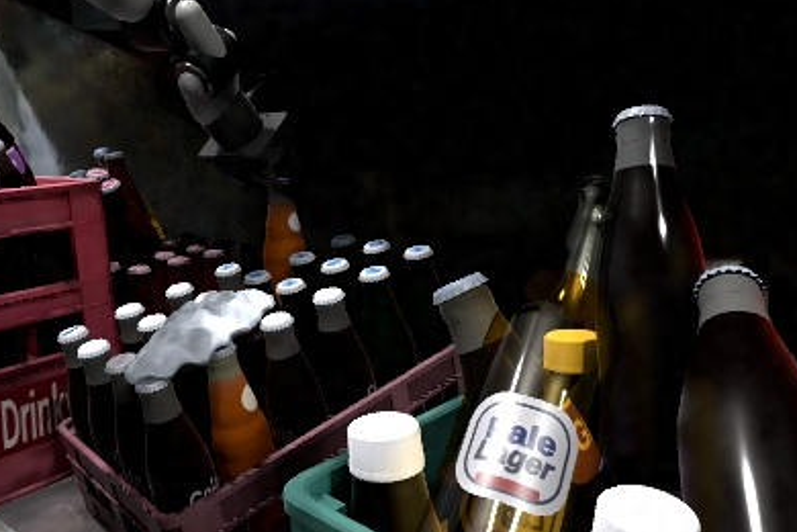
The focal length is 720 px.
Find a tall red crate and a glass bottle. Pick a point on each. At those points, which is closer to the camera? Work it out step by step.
Tall red crate: at (1, 455), depth ≈ 80.3 cm
Glass bottle: at (524, 530), depth ≈ 25.3 cm
Depths: 25.3 < 80.3
Closer to the camera: glass bottle
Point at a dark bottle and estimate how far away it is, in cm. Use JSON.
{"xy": [338, 371], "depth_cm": 68.0}
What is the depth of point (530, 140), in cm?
113.8
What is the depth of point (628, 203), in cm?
37.5
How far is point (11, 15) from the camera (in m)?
1.16
